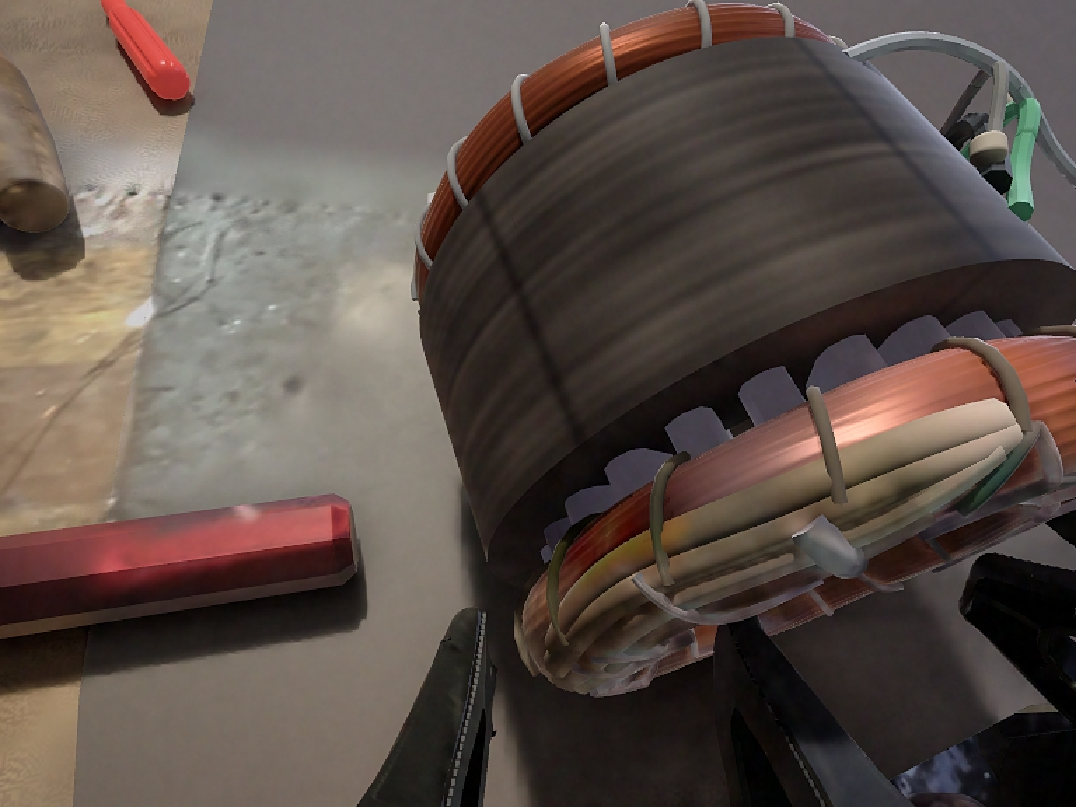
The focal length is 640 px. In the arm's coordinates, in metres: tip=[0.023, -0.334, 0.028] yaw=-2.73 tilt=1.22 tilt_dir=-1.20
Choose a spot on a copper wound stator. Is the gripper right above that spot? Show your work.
Copper wound stator: at (660, 315)
Going straight down, the gripper lands at: (573, 665)
Gap right in the picture ≈ -0.001 m
Gap up in the picture ≈ 0.027 m
Picture right, in the arm's axes = (cos(yaw), sin(yaw)) = (cos(-2.73), sin(-2.73)) = (-0.916, -0.400)
Picture up, in the arm's axes = (-sin(yaw), cos(yaw)) = (0.400, -0.916)
Move = gap right × picture right + gap up × picture up = -0.001 × (-0.916, -0.400) + 0.027 × (0.400, -0.916) = (0.012, -0.024) m
New position = tip + move = (0.023, -0.334) + (0.012, -0.024) = (0.035, -0.358) m
Distance to move = √(0.012² + (-0.024)²) = 0.027 m
Lined up (within 0.02 m)? 0.027 ≥ 0.02, so no
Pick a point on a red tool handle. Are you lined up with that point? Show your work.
Red tool handle: at (185, 556)
Going straight down, the gripper lands at: (573, 665)
Gap right in the picture ≈ -0.082 m
Gap up in the picture ≈ 0.019 m
Picture right, in the arm's axes = (cos(yaw), sin(yaw)) = (cos(-2.73), sin(-2.73)) = (-0.916, -0.400)
Picture up, in the arm's axes = (-sin(yaw), cos(yaw)) = (0.400, -0.916)
Move = gap right × picture right + gap up × picture up = -0.082 × (-0.916, -0.400) + 0.019 × (0.400, -0.916) = (0.083, 0.015) m
New position = tip + move = (0.023, -0.334) + (0.083, 0.015) = (0.106, -0.319) m
Distance to move = √(0.083² + 0.015²) = 0.084 m
Lined up (within 0.02 m)? 0.084 ≥ 0.02, so no
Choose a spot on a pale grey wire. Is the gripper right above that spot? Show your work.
Pale grey wire: at (980, 55)
Going straight down, the gripper lands at: (573, 665)
Gap right in the picture ≈ 0.056 m
Gap up in the picture ≈ 0.081 m
Picture right, in the arm's axes = (cos(yaw), sin(yaw)) = (cos(-2.73), sin(-2.73)) = (-0.916, -0.400)
Picture up, in the arm's axes = (-sin(yaw), cos(yaw)) = (0.400, -0.916)
Move = gap right × picture right + gap up × picture up = 0.056 × (-0.916, -0.400) + 0.081 × (0.400, -0.916) = (-0.019, -0.097) m
New position = tip + move = (0.023, -0.334) + (-0.019, -0.097) = (0.004, -0.431) m
Distance to move = √((-0.019)² + (-0.097)²) = 0.099 m
Lined up (within 0.02 m)? 0.099 ≥ 0.02, so no
